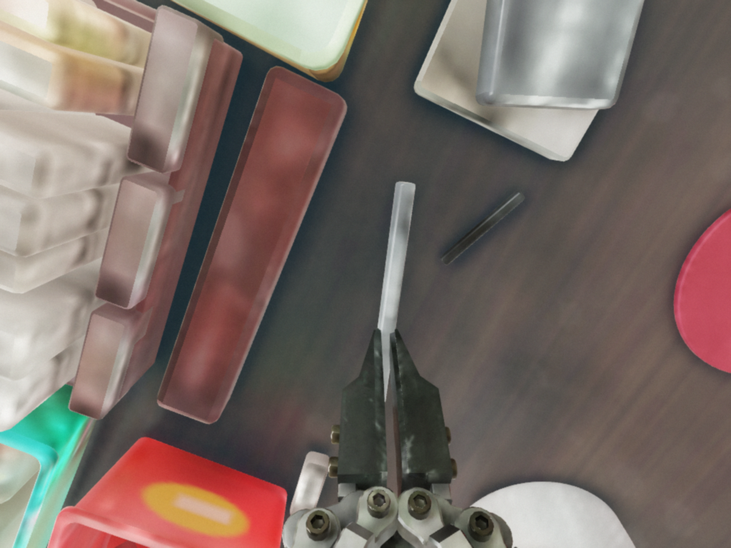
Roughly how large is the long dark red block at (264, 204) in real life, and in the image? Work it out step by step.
Physical size ≈ 14.5 cm
Opposite edges: (186, 416), (311, 80)
Apparent size = √((311 - 186)² + (416 - 80)²) = 358 px
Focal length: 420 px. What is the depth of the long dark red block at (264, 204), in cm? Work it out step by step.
Depth = focal length · physical size / apparent size = 420 · 14.5 / 358 = 17.0 cm
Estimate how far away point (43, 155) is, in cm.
10.3
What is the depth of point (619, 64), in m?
0.129
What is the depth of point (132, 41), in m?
0.119
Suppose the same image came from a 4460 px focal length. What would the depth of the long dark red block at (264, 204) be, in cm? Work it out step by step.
Depth = focal length · physical size / apparent size = 4460 · 14.5 / 358 = 180.6 cm
